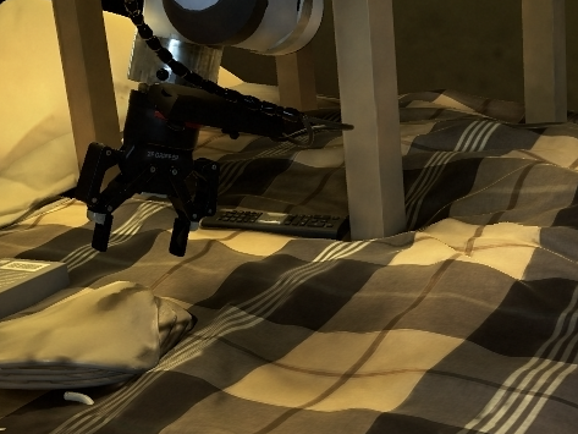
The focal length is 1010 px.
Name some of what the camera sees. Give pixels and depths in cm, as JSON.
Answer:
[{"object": "folded cloth", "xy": [146, 323], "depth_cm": 92.9}, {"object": "black remote control", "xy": [308, 225], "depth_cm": 123.8}]

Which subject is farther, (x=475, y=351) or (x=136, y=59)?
(x=136, y=59)

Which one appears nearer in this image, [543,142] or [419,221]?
[419,221]

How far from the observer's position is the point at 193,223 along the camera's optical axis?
3.456ft

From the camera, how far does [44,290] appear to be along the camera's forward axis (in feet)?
3.722

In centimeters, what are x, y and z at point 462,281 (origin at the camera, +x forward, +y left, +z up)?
(98.9, -17.0, -6.3)

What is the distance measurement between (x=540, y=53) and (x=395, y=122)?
45.7cm

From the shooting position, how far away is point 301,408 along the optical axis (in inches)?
31.15

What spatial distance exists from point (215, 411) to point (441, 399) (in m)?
0.175

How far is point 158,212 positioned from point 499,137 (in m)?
0.479

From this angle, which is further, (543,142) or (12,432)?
(543,142)

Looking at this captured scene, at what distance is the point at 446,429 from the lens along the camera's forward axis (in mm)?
715

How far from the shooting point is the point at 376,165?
1191mm

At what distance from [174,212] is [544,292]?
21.39 inches

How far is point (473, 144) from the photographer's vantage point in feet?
4.589

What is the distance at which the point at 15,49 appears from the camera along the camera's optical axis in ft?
5.369

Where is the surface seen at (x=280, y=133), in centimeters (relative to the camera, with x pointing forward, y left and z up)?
(98.2, 0.8, 8.1)

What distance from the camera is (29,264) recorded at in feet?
3.842
